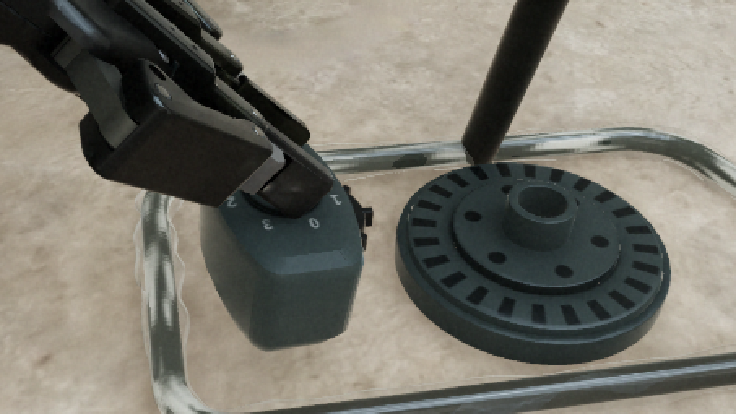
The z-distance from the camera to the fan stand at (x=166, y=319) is 354 millimetres.
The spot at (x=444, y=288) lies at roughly 377 millimetres from the camera.
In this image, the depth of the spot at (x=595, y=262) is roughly 390 millimetres.
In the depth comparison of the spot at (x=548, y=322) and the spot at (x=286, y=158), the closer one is the spot at (x=286, y=158).
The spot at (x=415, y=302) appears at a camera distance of 391 millimetres.
